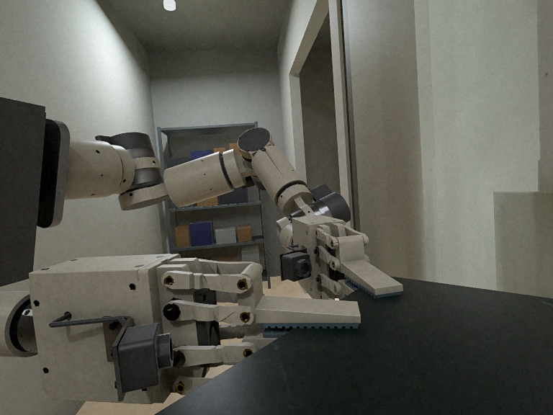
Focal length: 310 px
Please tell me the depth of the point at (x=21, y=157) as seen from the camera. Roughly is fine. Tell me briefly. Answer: I'd say 43 centimetres.
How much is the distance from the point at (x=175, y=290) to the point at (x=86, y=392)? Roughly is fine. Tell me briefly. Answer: About 9 centimetres.
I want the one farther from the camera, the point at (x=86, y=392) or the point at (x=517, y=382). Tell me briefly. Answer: Looks like the point at (x=86, y=392).
